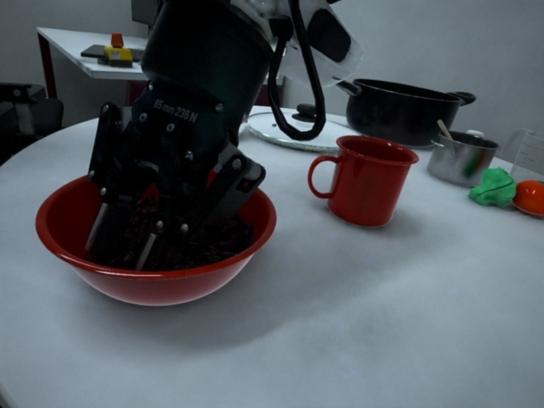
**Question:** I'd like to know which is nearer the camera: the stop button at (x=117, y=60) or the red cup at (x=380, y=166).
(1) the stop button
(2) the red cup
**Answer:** (2)

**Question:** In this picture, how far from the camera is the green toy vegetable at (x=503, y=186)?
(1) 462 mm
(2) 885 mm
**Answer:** (1)

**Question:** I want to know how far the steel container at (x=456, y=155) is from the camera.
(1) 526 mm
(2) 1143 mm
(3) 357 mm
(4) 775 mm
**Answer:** (1)

